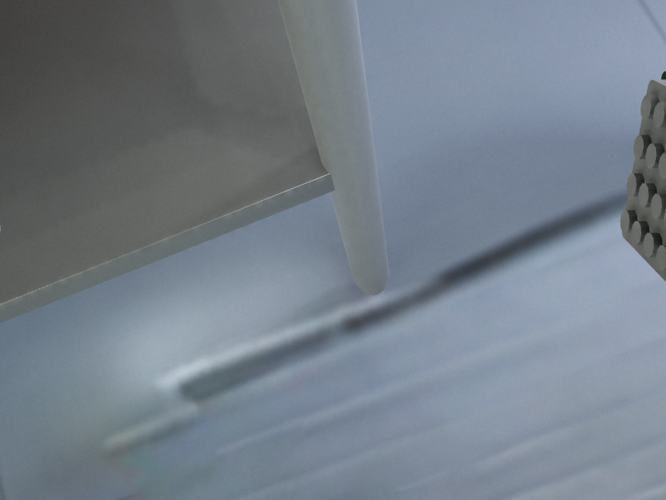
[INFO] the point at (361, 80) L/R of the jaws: right
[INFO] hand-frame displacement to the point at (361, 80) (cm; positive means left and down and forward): (-3.0, 5.7, 33.2)
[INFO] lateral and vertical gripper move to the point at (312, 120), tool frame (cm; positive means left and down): (-0.3, 8.7)
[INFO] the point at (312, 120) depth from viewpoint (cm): 48.5
